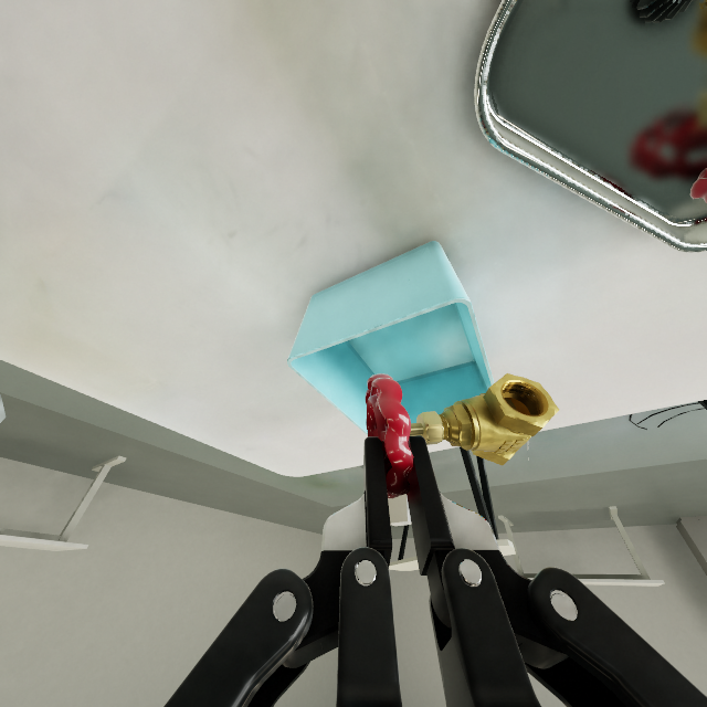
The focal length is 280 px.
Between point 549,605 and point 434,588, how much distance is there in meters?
0.026

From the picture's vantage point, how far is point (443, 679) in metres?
0.067

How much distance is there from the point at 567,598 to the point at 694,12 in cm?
19.9

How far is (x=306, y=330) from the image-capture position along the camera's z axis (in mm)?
174

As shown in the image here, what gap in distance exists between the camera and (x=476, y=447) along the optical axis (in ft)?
0.375

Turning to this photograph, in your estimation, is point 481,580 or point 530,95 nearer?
point 481,580

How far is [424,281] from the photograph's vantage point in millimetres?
146

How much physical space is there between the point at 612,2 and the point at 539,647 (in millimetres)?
202

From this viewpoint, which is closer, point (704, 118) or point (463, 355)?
point (704, 118)

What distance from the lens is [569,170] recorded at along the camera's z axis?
13.3 cm

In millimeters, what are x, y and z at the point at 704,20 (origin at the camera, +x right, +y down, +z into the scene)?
(130, -123, 102)

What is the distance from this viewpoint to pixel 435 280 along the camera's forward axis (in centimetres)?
14.2

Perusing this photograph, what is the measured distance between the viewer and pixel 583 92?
0.118m

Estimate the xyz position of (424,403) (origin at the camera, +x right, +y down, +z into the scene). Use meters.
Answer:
(0.066, 0.047, 0.256)

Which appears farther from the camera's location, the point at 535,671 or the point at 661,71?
the point at 661,71

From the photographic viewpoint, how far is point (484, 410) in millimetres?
115

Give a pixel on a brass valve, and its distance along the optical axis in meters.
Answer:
(493, 415), 0.112 meters

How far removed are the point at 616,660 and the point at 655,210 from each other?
0.204m
